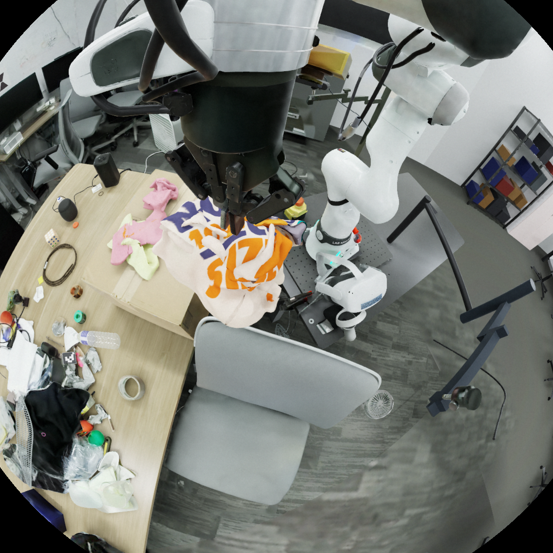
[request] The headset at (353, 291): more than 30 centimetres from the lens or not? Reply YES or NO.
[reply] YES
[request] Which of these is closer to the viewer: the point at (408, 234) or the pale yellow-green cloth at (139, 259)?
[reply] That's the pale yellow-green cloth at (139, 259).
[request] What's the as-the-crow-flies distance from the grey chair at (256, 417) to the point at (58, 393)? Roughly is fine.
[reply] I'd say 78 centimetres.
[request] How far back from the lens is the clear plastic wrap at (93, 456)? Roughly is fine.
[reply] 47 centimetres, roughly.
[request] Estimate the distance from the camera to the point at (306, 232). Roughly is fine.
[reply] Roughly 90 centimetres.
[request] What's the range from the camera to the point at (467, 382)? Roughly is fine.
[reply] It's roughly 30 centimetres from the lens.
